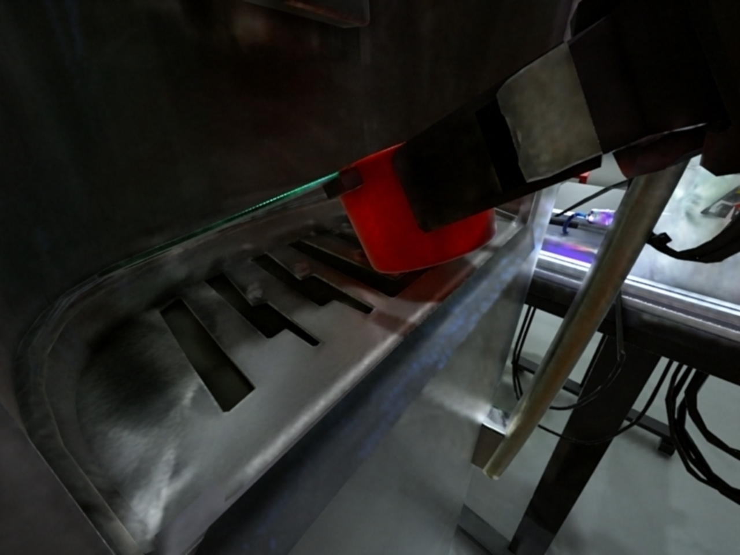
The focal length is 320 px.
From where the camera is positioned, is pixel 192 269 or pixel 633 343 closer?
pixel 192 269

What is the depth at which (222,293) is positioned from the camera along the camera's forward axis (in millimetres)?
127

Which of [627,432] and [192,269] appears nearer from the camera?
[192,269]

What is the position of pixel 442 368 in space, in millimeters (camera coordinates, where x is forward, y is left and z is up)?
(140, -31, -39)

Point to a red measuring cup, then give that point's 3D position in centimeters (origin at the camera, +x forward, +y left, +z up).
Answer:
(376, 187), at (9.9, -0.2, 2.7)

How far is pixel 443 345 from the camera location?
0.109m

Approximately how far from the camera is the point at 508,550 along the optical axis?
0.808 metres

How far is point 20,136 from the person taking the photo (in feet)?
0.245

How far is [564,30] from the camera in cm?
14.9

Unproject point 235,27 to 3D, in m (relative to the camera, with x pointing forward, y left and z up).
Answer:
(0.112, 0.046, 0.086)

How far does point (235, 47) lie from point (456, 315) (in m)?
0.122

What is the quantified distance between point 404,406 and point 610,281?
19.0 cm

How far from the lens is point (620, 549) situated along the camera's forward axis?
880 millimetres

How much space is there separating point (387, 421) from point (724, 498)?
1571 millimetres

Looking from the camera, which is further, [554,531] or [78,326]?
[554,531]

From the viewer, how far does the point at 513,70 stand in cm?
16.5

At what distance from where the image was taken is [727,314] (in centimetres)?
29.9

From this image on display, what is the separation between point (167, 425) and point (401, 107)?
0.591 feet
